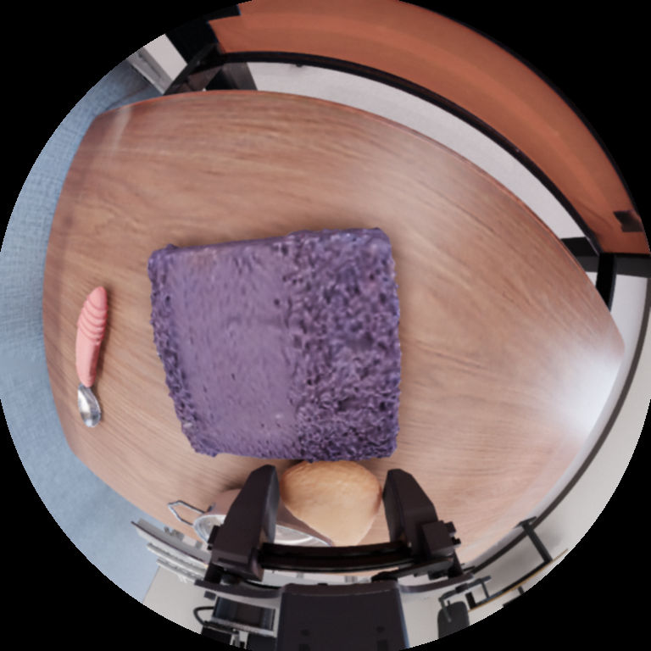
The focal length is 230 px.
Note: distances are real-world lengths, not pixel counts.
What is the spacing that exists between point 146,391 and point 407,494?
15.2 centimetres

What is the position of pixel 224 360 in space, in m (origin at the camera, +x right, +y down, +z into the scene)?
(-0.040, 0.014, 0.084)

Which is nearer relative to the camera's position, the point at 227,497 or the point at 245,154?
the point at 245,154

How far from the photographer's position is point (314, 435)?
0.089 meters

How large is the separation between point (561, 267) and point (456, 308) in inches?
3.85

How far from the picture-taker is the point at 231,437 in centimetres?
9.2

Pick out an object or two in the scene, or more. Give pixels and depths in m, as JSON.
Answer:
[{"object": "spoon", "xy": [87, 340], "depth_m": 0.085}, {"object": "purple cloth", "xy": [299, 353], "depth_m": 0.081}]

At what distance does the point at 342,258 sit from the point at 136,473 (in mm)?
242

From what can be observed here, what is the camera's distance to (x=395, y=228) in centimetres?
9.0

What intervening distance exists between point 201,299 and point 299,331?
4.1cm

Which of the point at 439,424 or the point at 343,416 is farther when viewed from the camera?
the point at 439,424

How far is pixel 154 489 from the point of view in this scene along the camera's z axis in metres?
0.129

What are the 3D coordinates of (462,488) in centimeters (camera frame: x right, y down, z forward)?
(10.6, 12.6, 12.3)

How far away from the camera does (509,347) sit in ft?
0.329

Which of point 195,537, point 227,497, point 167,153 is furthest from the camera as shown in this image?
point 195,537

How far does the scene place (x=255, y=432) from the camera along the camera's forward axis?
0.091 metres

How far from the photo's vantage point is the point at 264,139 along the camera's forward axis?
0.265 feet

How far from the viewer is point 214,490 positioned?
0.403 feet
